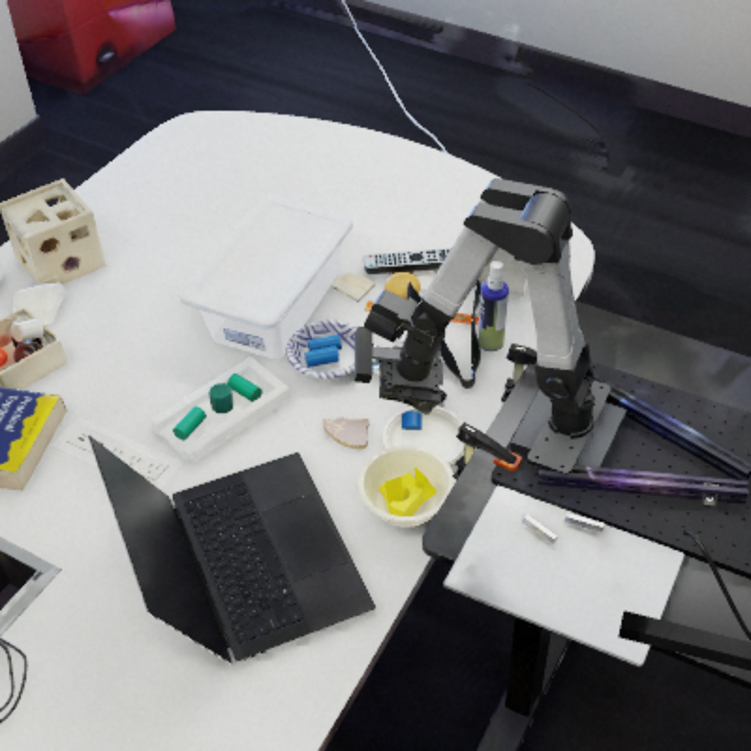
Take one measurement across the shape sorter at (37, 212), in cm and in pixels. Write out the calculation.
Actual size ≈ 12.6 cm
Edges: (12, 223), (73, 198)
Apparent size = √((73 − 12)² + (223 − 198)²) = 66 px
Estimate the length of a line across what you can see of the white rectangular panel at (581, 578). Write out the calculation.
Actual size ≈ 29.0 cm
Edges: (469, 536), (662, 610)
Apparent size = √((662 − 469)² + (610 − 536)²) = 207 px
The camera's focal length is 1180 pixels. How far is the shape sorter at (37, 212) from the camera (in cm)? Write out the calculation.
Depth = focal length × actual size ÷ apparent size = 1180 × 12.6 ÷ 66 = 225.3 cm
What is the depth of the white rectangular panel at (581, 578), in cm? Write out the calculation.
Depth = focal length × actual size ÷ apparent size = 1180 × 29.0 ÷ 207 = 165.3 cm
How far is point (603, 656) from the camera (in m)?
2.60
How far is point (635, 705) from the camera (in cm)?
252.1
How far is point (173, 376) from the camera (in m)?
2.16
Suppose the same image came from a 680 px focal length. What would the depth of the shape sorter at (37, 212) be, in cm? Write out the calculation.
Depth = focal length × actual size ÷ apparent size = 680 × 12.6 ÷ 66 = 129.8 cm
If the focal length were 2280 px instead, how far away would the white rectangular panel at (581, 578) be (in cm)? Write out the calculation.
Depth = focal length × actual size ÷ apparent size = 2280 × 29.0 ÷ 207 = 319.4 cm
